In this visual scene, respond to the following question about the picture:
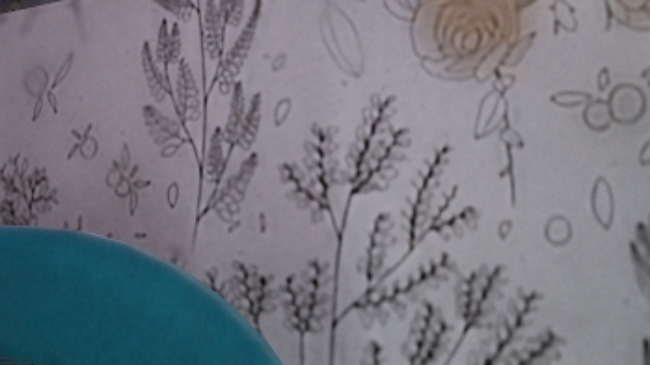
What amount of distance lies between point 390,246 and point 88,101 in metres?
0.096

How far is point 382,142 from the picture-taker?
18.1 centimetres

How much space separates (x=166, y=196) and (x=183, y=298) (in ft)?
0.406

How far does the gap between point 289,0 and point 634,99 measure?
0.289ft

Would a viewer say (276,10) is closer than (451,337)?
No

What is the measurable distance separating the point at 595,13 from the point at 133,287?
137mm

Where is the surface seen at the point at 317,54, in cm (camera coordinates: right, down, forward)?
(-0.2, -3.3, 18.9)

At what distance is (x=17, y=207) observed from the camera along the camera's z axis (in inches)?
8.13

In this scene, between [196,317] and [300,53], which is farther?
[300,53]

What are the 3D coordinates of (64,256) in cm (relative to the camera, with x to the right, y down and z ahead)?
(-2.8, 0.8, 7.7)

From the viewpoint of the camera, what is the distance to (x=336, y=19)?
0.189 meters

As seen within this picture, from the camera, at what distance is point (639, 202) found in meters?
0.163

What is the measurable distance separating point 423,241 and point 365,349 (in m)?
0.030

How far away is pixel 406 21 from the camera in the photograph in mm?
184

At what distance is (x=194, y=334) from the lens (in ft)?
0.236

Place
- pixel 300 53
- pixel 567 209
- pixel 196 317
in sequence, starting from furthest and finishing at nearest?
pixel 300 53 → pixel 567 209 → pixel 196 317

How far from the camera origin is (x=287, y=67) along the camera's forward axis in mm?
191

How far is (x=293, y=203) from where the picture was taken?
0.184m

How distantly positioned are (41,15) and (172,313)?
169 millimetres

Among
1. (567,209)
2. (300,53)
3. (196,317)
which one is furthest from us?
(300,53)

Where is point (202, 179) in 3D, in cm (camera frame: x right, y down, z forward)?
(-3.3, -0.1, 19.2)

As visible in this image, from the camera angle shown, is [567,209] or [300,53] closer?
[567,209]

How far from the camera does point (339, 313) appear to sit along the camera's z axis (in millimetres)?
177
